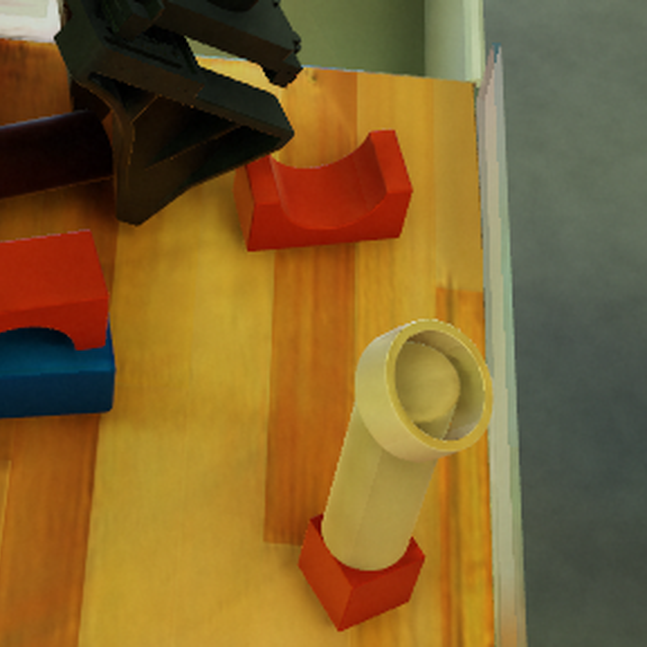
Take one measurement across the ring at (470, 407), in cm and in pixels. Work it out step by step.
Real size ≈ 4.2 cm
Edge pixels: (361, 416), (487, 366)
Size in the image = √((487 − 361)² + (416 − 366)²) = 136 px
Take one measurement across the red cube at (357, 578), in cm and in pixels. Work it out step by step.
Real size ≈ 4.0 cm
Edge pixels: (297, 565), (413, 591)
Size in the image = √((413 − 297)² + (591 − 565)²) = 119 px
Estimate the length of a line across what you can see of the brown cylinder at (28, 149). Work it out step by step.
Real size ≈ 2.7 cm
Edge pixels: (23, 121), (38, 192)
Size in the image = √((38 − 23)² + (192 − 121)²) = 73 px
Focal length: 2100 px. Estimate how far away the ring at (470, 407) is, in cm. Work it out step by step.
Depth = focal length × real size / size in the image = 2100 × 4.2 / 136 = 64.9 cm
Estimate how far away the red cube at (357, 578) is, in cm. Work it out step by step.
Depth = focal length × real size / size in the image = 2100 × 4.0 / 119 = 70.6 cm
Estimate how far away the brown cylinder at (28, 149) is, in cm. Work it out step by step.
Depth = focal length × real size / size in the image = 2100 × 2.7 / 73 = 77.7 cm
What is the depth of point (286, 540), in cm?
72.0
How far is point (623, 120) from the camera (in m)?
1.568
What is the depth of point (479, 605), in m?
0.709
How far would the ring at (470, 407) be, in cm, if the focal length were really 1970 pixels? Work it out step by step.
Depth = focal length × real size / size in the image = 1970 × 4.2 / 136 = 60.8 cm
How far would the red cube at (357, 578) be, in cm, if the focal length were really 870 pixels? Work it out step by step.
Depth = focal length × real size / size in the image = 870 × 4.0 / 119 = 29.2 cm
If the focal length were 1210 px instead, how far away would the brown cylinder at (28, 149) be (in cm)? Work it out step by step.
Depth = focal length × real size / size in the image = 1210 × 2.7 / 73 = 44.8 cm
